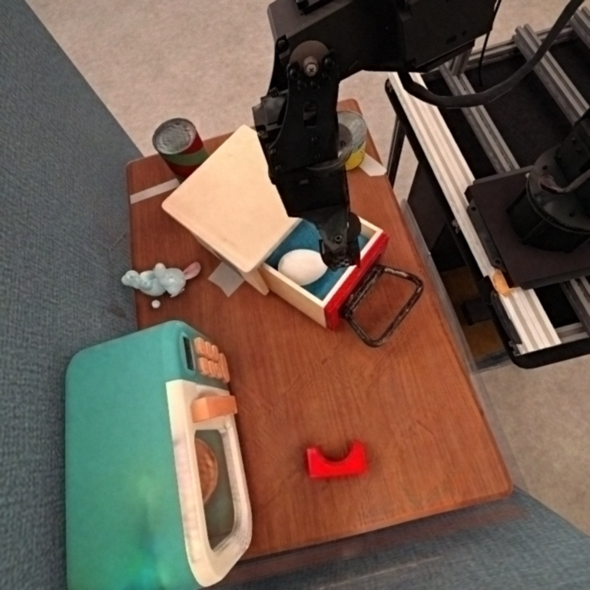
(1) What's the camera's distance to the red arch block located at x=354, y=466 (centimetres)? A rough figure will do.
Solution: 36 centimetres
(2) Find the depth of the blue plush toy located at x=159, y=273. [centimetres] A rough figure will do.
Solution: 45 centimetres
(3) From where this photo was taken, how far away is the wooden drawer box located at x=223, y=214 (centimetres)? A rough figure will do.
Solution: 40 centimetres
(4) Looking at this photo, is the point at x=355, y=277 farther from the camera than the point at x=180, y=112? True or false?
Solution: false
